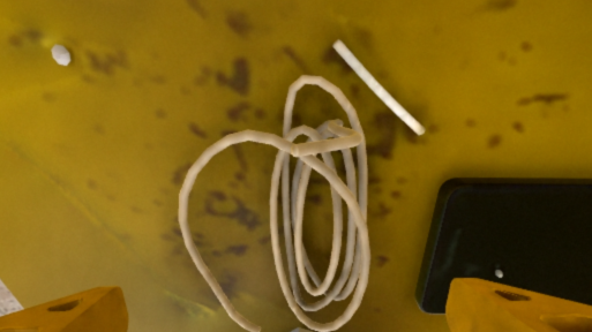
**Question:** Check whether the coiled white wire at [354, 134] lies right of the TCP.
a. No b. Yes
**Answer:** b

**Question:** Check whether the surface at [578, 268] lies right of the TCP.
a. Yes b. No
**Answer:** a

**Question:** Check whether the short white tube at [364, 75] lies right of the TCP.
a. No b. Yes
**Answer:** b

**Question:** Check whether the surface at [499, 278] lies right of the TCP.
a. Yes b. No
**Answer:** a

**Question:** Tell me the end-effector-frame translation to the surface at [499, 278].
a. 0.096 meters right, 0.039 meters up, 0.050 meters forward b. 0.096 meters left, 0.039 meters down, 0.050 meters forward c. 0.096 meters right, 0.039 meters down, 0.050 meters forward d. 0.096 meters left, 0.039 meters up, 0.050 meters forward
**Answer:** c

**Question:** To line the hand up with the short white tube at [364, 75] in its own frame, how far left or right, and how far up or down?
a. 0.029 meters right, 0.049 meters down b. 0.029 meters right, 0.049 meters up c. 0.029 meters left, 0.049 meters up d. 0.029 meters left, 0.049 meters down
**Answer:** b

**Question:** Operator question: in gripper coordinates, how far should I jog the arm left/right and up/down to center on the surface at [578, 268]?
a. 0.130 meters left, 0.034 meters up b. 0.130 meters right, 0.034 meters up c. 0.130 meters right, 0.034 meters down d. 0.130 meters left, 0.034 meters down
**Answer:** c

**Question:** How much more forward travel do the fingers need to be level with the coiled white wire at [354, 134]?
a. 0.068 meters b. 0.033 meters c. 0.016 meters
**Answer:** c

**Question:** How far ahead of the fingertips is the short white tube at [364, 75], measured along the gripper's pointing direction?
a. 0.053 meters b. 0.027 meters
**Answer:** a

